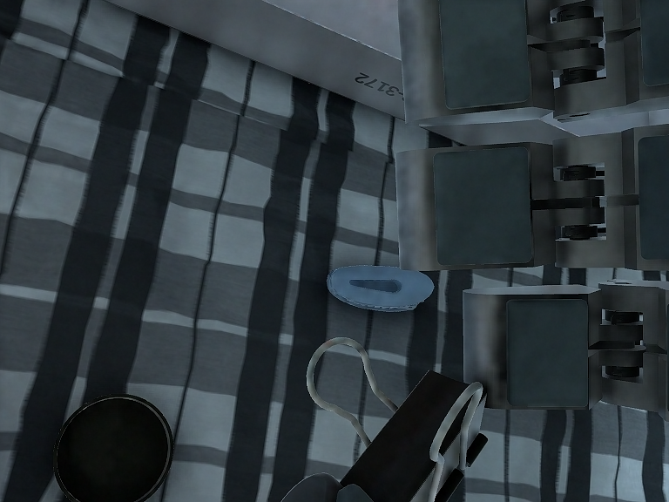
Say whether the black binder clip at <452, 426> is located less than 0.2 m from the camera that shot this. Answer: Yes.
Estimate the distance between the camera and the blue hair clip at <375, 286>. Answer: 0.220 m.
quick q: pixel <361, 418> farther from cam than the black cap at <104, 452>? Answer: Yes.
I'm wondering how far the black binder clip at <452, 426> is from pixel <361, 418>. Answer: 0.097 m.
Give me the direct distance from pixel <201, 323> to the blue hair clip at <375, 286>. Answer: 0.063 m.
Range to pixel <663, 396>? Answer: 0.123 m.
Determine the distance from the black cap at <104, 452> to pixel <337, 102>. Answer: 0.151 m.
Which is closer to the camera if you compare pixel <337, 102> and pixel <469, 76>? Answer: Pixel <469, 76>.
